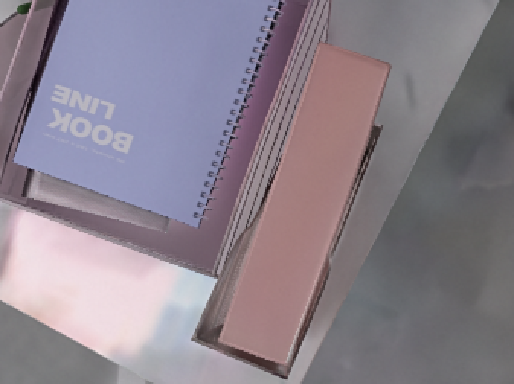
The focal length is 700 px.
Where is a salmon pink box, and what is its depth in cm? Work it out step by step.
Location: (308, 197)
Opposite edges: (255, 354), (356, 52)
Apparent span = sqrt((356 - 255)^2 + (354 - 52)^2) = 318 px
Actual span: about 24.2 cm
Depth = focal length * actual span / apparent span = 700 * 24.2 / 318 = 53.3 cm
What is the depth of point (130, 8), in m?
0.620
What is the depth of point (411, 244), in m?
1.568
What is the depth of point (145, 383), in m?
1.636
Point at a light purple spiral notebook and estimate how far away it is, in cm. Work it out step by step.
Location: (156, 145)
Opposite edges: (62, 20), (249, 87)
Apparent span = sqrt((249 - 62)^2 + (87 - 20)^2) = 199 px
Actual span: about 18.0 cm
Depth = focal length * actual span / apparent span = 700 * 18.0 / 199 = 63.3 cm
